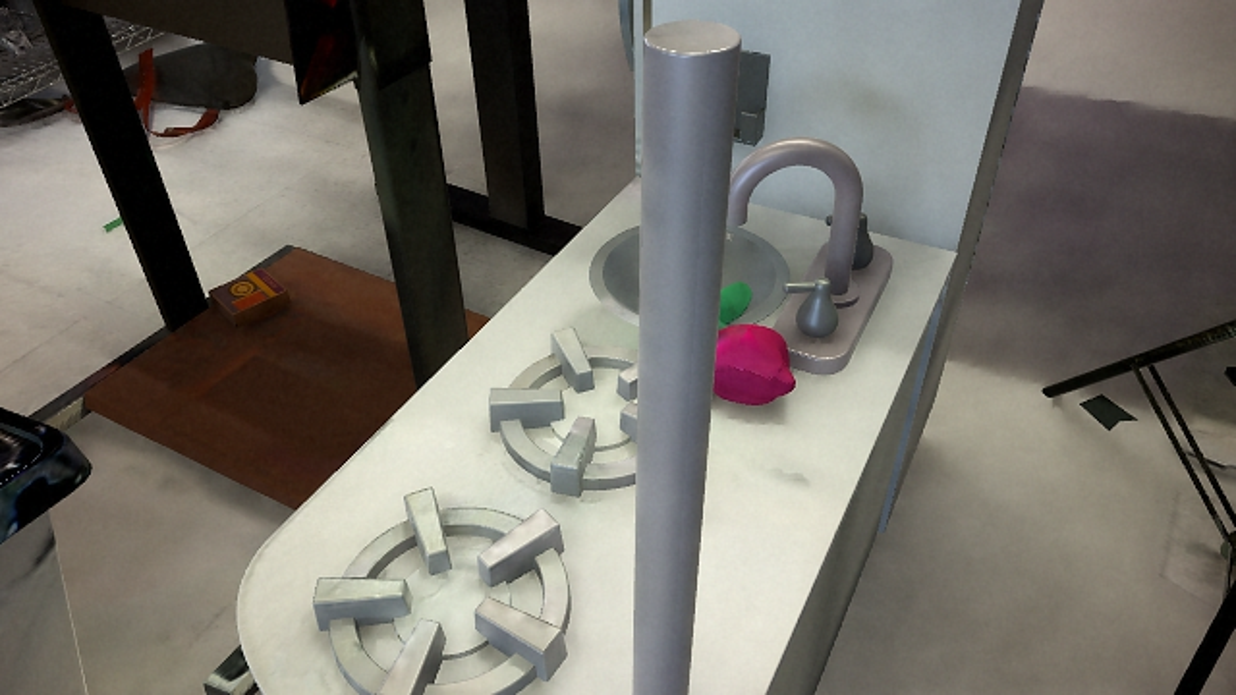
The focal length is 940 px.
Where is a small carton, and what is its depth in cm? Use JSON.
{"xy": [259, 296], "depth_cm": 138.0}
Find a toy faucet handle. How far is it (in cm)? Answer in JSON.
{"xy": [814, 321], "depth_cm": 66.8}
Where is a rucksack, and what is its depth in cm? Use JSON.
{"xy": [199, 66], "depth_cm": 208.2}
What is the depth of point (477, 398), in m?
0.659
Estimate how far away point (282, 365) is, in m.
1.297
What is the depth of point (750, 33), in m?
0.763
